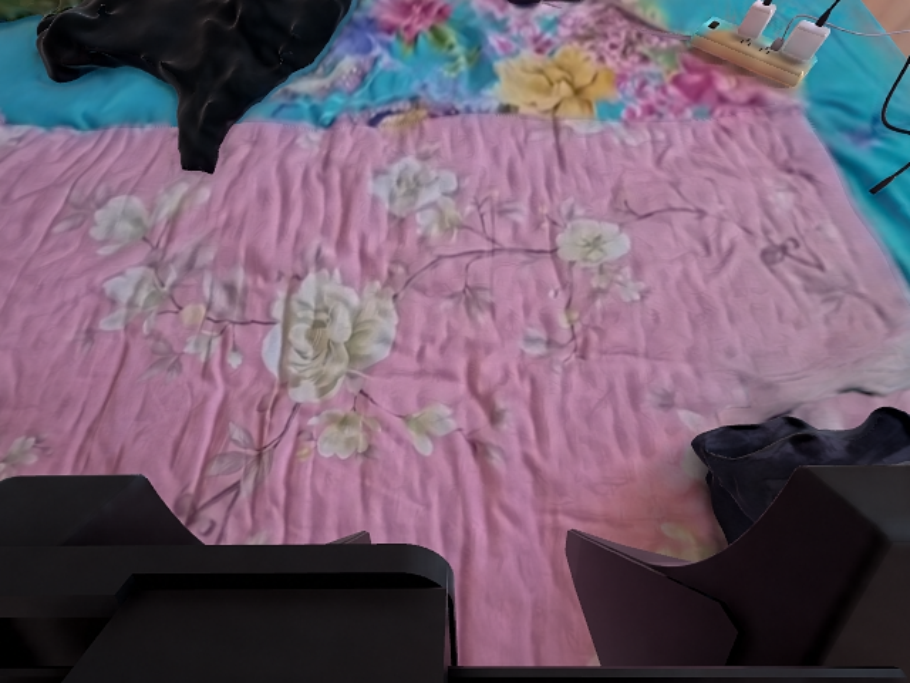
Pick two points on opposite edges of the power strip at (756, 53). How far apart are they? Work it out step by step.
True span ≈ 18.2 cm
Edges: (696, 29), (807, 73)
Span in the image = √((807 - 696)² + (73 - 29)²) = 119 px
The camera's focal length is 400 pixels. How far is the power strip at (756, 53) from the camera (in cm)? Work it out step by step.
Depth = focal length · true span / span in the image = 400 · 18.2 / 119 = 61.2 cm
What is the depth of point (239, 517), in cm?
37.5
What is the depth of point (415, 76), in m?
0.663
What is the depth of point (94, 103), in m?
0.638
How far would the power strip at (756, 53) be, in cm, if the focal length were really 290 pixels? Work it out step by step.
Depth = focal length · true span / span in the image = 290 · 18.2 / 119 = 44.4 cm
